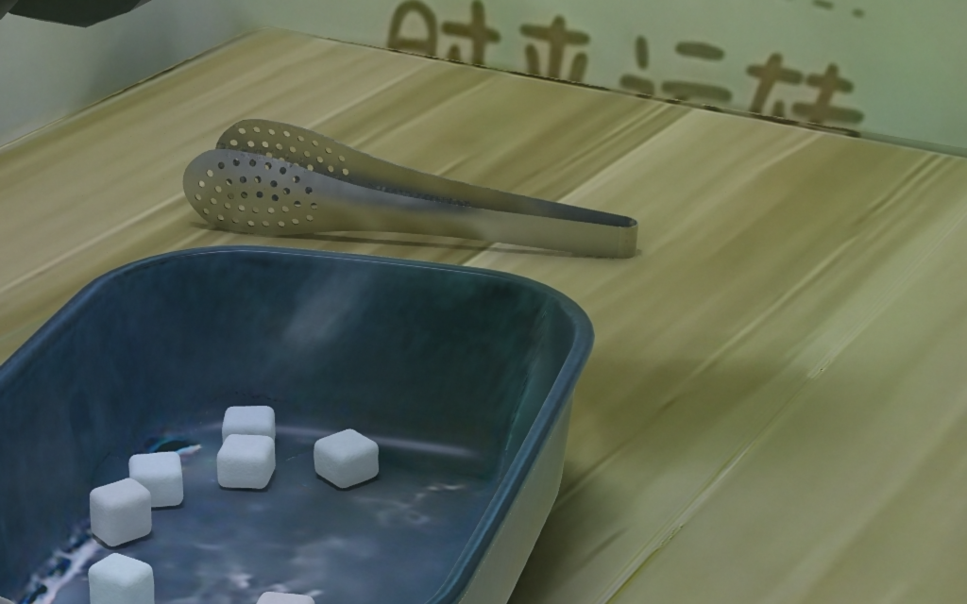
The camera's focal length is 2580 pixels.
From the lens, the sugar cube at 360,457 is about 819 millimeters away.
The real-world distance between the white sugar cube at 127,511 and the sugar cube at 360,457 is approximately 79 millimeters.
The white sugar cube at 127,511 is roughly 20 millimeters across.
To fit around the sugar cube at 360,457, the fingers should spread 22 millimeters.
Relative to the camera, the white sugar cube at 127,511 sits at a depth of 784 millimeters.
